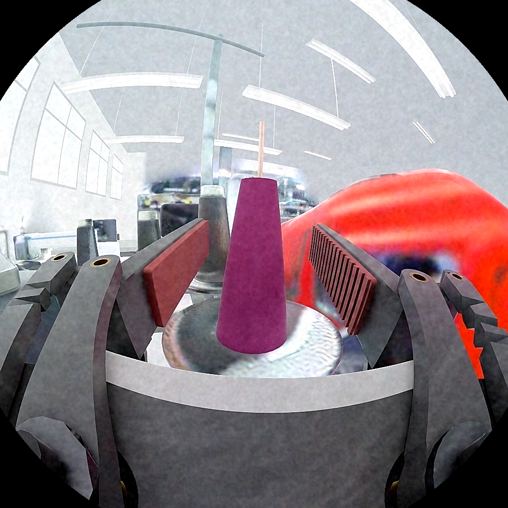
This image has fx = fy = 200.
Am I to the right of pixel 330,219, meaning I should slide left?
Nope.
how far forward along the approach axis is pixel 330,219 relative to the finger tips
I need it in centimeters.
11.0
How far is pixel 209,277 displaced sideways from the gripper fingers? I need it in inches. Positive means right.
-2.2
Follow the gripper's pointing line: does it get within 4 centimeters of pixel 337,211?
Nope.
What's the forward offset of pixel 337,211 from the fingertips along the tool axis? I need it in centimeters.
10.3
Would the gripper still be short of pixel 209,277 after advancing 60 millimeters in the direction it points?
Yep.
